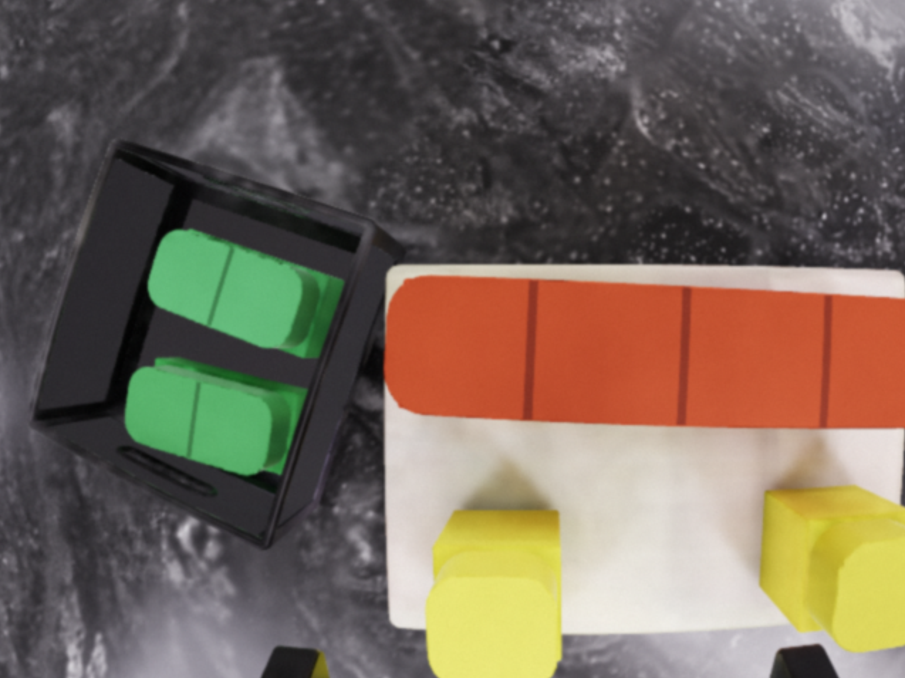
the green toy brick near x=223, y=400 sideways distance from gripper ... Left by 10.8 cm.
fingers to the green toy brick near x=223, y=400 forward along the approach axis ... 12.2 cm.
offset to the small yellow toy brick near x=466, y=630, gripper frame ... Left by 1.7 cm, down by 2.1 cm, forward by 3.5 cm.
